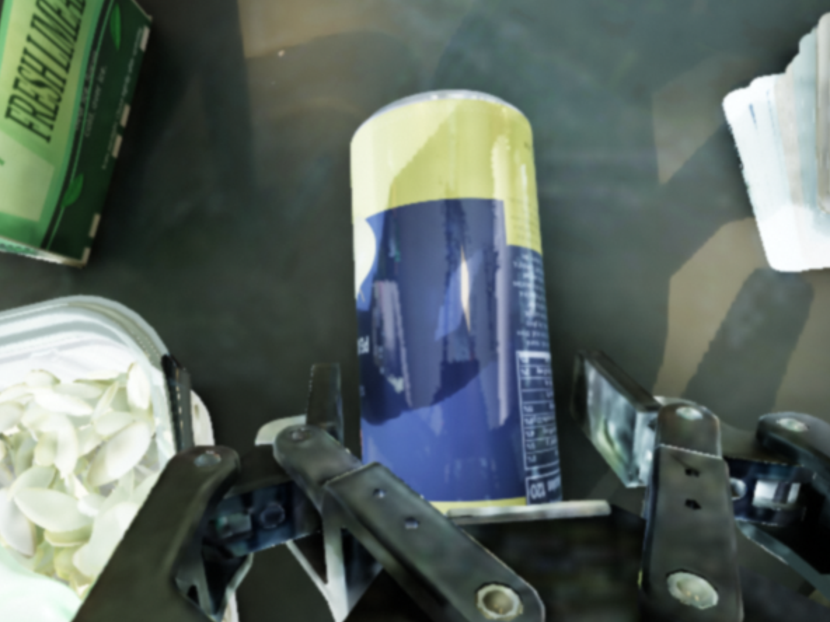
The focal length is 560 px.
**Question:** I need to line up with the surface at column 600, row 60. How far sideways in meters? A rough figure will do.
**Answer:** 0.06 meters right

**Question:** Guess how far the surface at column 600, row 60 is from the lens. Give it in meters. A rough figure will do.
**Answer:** 0.20 meters

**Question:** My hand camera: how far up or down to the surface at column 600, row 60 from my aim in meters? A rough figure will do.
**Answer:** 0.09 meters up

